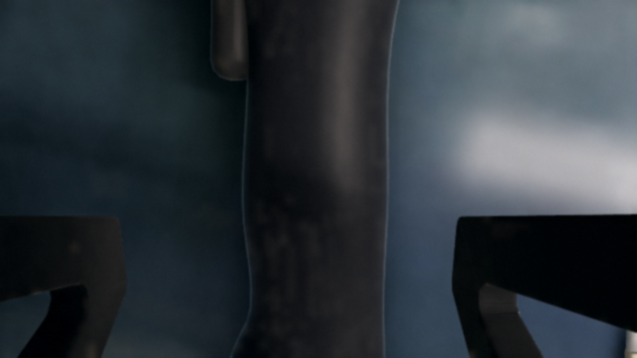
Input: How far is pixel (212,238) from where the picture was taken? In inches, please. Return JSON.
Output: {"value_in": 6.1}
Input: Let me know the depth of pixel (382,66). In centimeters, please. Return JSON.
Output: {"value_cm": 11.8}
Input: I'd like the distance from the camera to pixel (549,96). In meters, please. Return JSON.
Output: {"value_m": 0.150}
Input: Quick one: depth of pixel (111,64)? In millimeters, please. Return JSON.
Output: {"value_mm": 155}
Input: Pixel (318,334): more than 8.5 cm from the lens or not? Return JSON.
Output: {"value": true}
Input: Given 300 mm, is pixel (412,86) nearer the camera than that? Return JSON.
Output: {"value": true}
